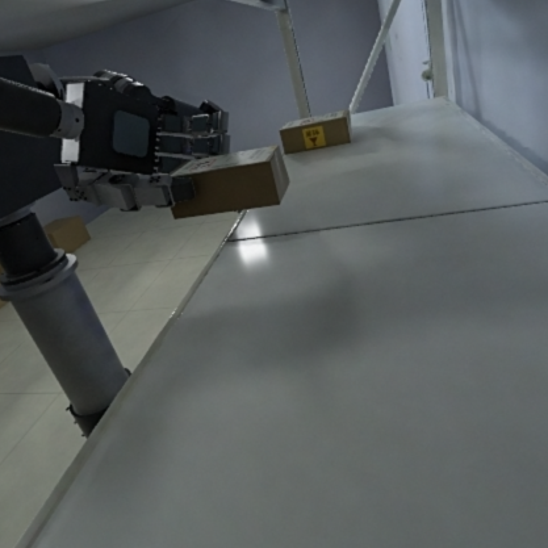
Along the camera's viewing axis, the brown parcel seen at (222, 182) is 0.458 m out.
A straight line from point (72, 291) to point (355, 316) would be 0.769 m long.
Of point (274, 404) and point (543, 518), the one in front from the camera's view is point (543, 518).
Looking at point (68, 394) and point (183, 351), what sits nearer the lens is point (183, 351).
